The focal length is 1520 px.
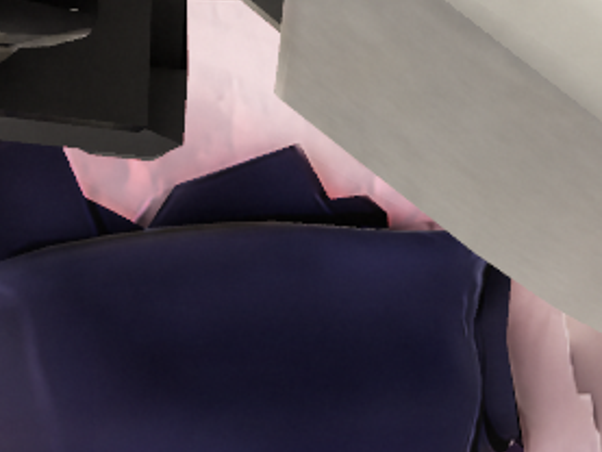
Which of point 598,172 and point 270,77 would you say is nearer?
point 598,172

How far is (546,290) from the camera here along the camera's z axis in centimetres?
22.9

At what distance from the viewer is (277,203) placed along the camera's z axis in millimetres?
482

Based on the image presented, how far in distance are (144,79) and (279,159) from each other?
16.1 centimetres

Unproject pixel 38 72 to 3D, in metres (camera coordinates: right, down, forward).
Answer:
(-0.056, -0.033, 0.319)

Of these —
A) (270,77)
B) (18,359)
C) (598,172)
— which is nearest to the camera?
(598,172)

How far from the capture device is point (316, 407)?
0.453 meters

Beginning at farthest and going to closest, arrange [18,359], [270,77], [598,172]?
[270,77] > [18,359] > [598,172]

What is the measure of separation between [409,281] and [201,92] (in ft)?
0.293

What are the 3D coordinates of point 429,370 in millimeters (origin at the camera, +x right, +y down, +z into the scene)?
(40, 45, 476)

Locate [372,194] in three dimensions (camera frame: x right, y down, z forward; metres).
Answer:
(0.023, -0.010, 0.501)

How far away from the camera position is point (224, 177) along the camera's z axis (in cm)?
47.9

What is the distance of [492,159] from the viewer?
0.189 metres

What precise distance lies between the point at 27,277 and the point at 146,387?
0.047 metres

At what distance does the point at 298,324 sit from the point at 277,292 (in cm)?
1.2

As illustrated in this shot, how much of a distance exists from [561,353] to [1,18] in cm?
32.5

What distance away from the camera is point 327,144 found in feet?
1.638

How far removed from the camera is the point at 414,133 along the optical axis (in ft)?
0.661

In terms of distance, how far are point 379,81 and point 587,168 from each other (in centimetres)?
3.3

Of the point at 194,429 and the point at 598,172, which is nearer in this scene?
the point at 598,172

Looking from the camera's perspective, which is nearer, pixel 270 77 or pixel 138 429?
pixel 138 429

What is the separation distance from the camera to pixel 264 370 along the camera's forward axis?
450mm

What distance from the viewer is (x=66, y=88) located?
321mm
